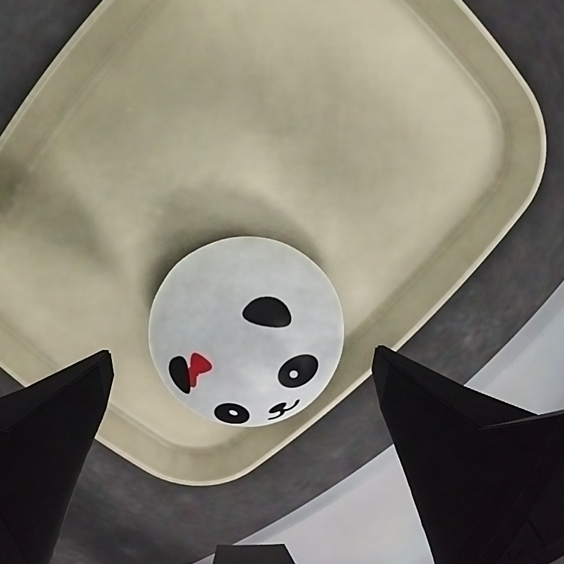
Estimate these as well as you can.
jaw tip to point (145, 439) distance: 8.8 cm
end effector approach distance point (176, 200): 4.0 cm
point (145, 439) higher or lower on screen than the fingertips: lower
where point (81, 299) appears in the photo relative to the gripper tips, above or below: above
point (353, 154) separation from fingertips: 8.6 cm
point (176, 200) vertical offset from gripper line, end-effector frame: up 4.6 cm
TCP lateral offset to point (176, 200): left 2.4 cm
